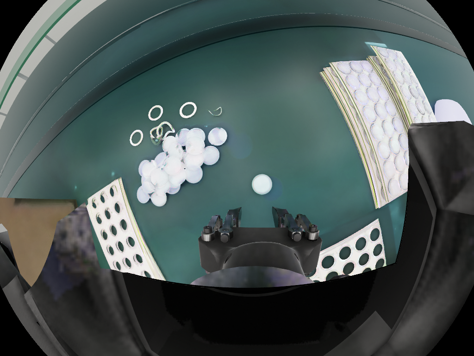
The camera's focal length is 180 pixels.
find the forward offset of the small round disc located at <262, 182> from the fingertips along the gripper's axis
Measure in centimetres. 4.3 centimetres.
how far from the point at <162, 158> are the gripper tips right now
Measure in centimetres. 18.1 centimetres in a straight line.
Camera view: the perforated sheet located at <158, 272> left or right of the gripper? Left, I think.
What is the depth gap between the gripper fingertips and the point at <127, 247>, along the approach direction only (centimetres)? Approximately 1.5 centimetres.
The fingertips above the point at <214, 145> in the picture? No.
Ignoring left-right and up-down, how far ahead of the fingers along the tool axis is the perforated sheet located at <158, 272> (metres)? The perforated sheet located at <158, 272> is 0.009 metres ahead.
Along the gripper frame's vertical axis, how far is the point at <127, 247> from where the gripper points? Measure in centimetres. For the arm to point straight at the point at <127, 247>, its up/down shift in the gripper's frame is 9.8 centimetres down.
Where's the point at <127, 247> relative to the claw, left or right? Pretty sure it's left.
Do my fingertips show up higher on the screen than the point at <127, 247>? Yes.
